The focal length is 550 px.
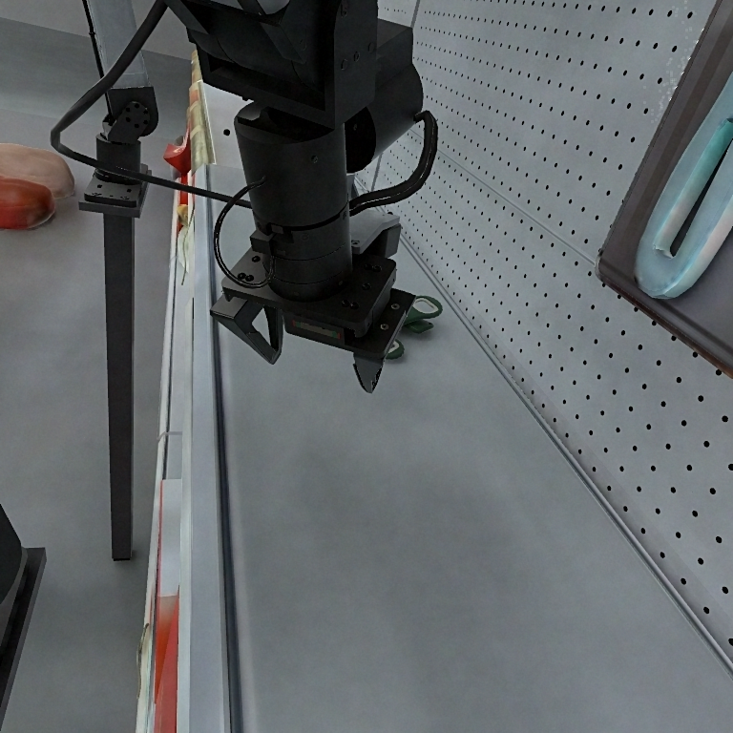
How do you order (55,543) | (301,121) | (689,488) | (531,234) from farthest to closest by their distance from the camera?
1. (55,543)
2. (531,234)
3. (689,488)
4. (301,121)

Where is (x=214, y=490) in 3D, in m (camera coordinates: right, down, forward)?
(-0.114, 0.093, 0.408)

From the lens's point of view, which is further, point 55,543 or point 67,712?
point 55,543

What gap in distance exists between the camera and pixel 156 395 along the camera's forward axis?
1.853 metres

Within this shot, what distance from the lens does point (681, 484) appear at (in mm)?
438

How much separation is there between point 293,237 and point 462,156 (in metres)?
0.605

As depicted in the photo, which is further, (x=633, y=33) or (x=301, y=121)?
(x=633, y=33)

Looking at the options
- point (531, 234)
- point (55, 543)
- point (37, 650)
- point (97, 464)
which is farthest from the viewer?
point (97, 464)

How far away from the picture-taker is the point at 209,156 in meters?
1.168

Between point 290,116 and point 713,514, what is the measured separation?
1.332ft

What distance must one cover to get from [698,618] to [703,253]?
0.380 m

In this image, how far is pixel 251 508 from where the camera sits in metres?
0.401

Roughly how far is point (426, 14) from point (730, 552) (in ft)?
3.267

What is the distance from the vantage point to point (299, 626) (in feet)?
1.096

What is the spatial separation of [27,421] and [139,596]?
0.710 meters

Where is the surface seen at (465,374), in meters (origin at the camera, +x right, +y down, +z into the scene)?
(0.115, 0.009, 0.636)

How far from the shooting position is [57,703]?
1044mm

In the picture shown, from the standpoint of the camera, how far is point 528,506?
18.58 inches

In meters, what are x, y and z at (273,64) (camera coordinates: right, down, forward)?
(-0.040, -0.130, 0.235)

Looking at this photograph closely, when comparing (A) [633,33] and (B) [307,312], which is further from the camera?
(A) [633,33]

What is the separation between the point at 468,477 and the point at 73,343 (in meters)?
1.908

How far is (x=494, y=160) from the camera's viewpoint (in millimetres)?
736

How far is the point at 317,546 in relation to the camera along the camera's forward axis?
0.386 meters
